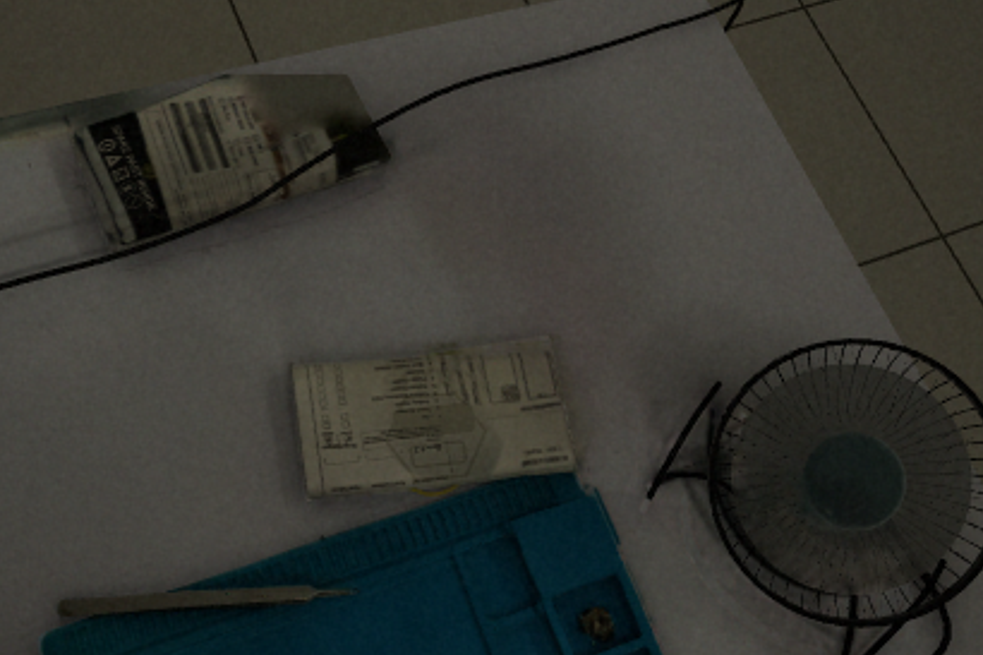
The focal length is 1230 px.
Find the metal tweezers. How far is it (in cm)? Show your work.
Location: (85, 605)
Endpoints: (57, 608), (357, 591)
Size in pixels = √((357 - 57)² + (608 - 591)²) = 300 px
Physical size ≈ 15.4 cm
Depth = focal length × physical size / size in pixels = 1230 × 15.4 / 300 = 63.1 cm
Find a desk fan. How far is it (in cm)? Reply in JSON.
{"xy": [854, 502], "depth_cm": 64.5}
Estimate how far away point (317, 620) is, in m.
0.649
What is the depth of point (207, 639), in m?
0.636
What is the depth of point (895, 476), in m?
0.642
